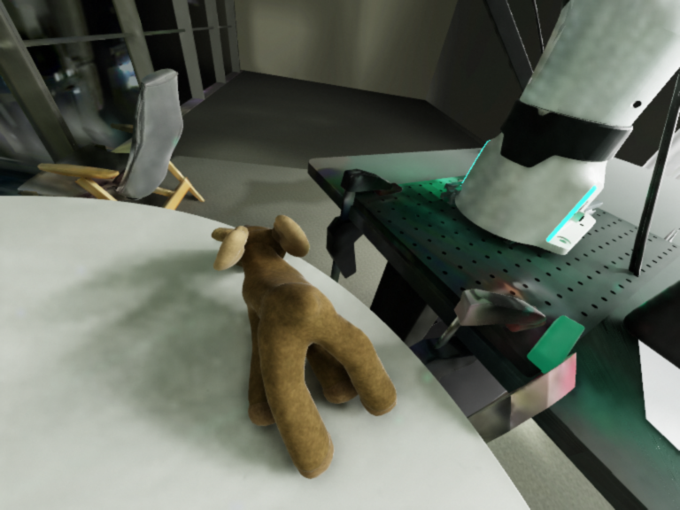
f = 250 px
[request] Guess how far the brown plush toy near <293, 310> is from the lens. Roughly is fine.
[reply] about 0.14m
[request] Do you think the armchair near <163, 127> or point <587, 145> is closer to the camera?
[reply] point <587, 145>
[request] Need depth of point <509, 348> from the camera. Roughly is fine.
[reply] about 0.22m
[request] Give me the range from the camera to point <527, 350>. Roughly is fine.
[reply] about 0.22m
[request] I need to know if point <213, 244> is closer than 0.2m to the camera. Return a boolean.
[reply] false
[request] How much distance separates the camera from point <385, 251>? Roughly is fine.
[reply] about 0.33m
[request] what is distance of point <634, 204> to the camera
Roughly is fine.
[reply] about 0.57m
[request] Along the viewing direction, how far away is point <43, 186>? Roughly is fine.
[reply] about 1.42m
